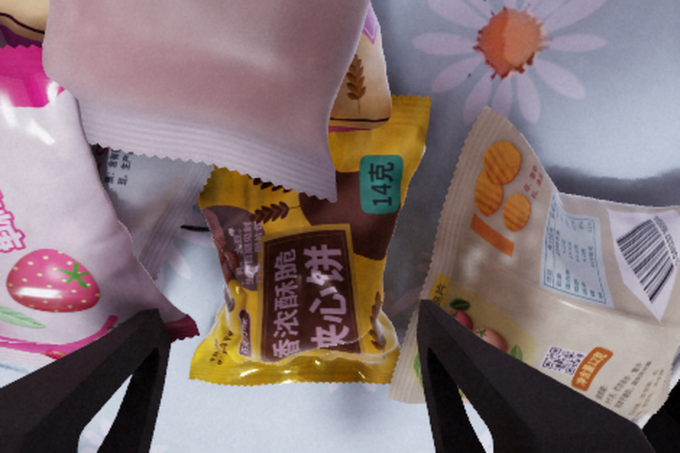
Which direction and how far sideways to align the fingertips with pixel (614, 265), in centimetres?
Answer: Right: 10.0 centimetres.
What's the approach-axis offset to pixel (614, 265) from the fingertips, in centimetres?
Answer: 1.4 centimetres.
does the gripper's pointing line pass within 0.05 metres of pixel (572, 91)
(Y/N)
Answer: N.
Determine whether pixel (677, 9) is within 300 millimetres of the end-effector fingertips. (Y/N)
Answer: Y.
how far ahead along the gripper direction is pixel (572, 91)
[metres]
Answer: 0.074 metres.
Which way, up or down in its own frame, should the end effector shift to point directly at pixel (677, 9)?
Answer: Up.
